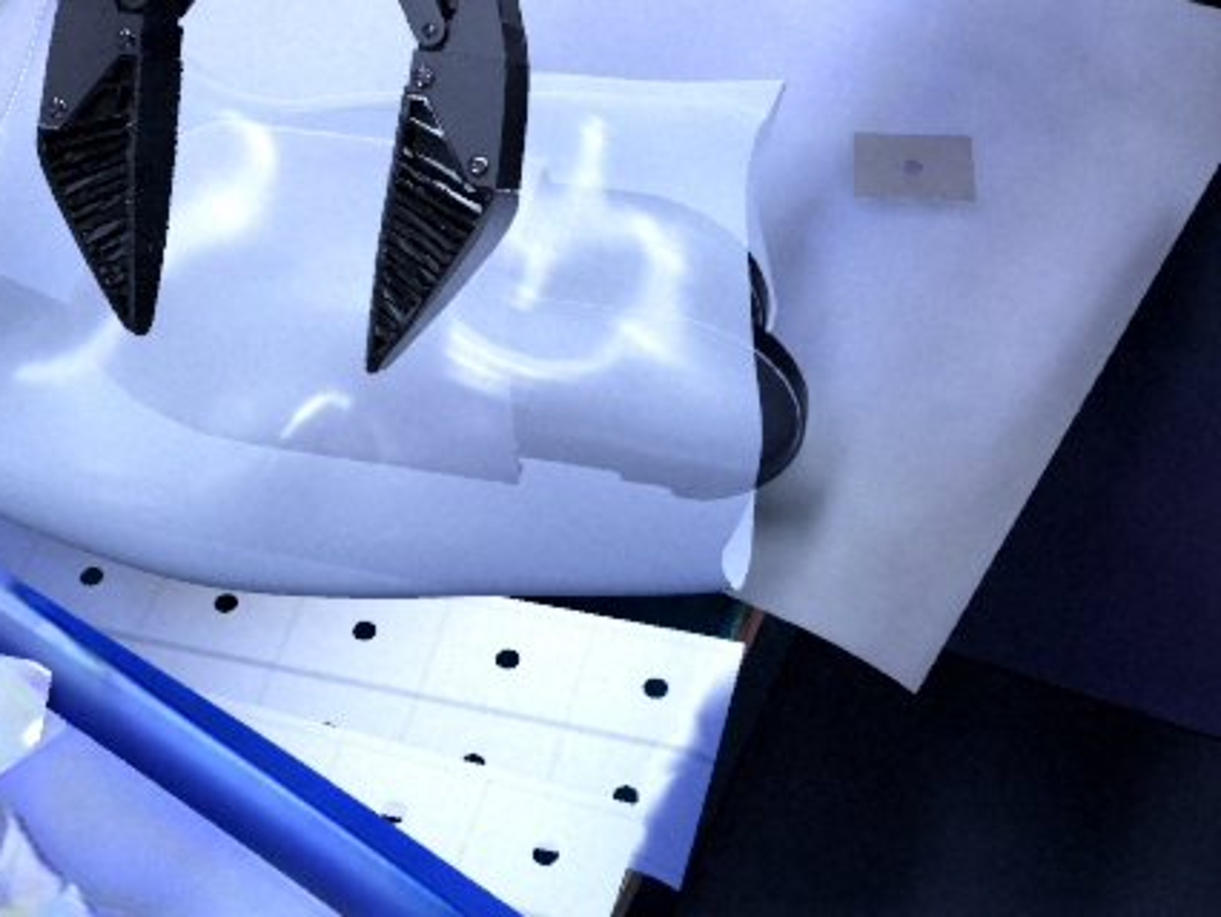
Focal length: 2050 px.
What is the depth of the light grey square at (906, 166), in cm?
77.5
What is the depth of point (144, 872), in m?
0.596
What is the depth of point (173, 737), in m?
0.609
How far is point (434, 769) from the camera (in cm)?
62.8
